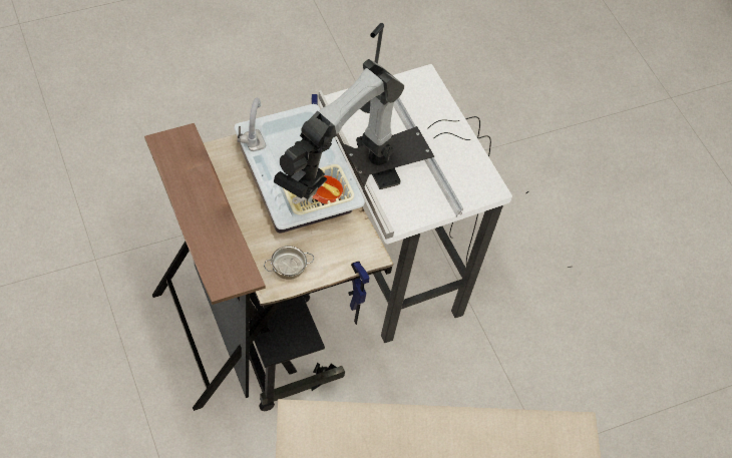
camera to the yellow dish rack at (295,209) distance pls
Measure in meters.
3.03 m.
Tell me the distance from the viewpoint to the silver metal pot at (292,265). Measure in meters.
3.03 m.
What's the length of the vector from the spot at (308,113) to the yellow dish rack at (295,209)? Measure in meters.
0.37 m.
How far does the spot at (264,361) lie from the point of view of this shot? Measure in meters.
3.28 m.
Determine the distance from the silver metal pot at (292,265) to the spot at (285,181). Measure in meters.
0.30 m.
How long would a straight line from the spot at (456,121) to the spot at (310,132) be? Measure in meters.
0.73 m.
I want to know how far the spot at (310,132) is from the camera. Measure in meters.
2.80 m.
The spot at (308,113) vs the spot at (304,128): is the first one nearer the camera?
No.
